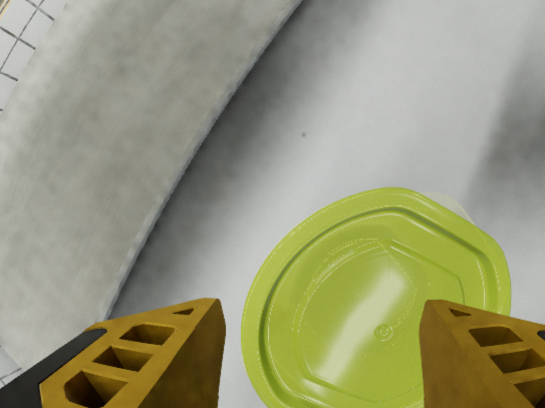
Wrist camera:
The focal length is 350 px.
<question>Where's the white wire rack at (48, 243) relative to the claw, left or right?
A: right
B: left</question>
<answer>B</answer>
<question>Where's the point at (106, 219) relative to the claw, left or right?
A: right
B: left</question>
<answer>B</answer>
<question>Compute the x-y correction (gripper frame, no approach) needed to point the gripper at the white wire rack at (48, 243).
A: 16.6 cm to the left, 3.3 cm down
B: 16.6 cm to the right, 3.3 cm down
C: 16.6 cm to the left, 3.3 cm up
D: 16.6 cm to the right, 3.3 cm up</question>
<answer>A</answer>
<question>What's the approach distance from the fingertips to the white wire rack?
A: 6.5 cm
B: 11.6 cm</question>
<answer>A</answer>
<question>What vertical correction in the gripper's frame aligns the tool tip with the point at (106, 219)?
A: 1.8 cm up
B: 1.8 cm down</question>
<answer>B</answer>
